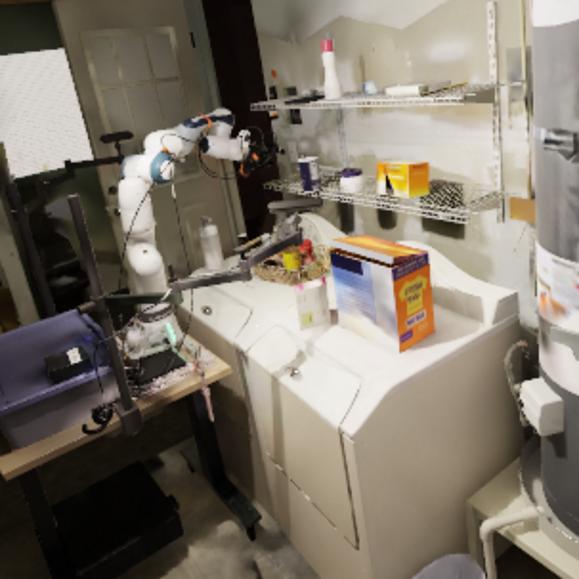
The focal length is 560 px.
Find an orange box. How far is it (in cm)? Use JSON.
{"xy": [415, 178], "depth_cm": 200.1}
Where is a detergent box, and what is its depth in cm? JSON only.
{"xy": [386, 291], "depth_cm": 159.9}
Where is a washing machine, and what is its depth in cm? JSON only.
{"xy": [308, 430], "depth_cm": 167.8}
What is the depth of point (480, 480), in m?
1.813
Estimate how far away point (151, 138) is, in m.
2.026
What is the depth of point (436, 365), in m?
1.590
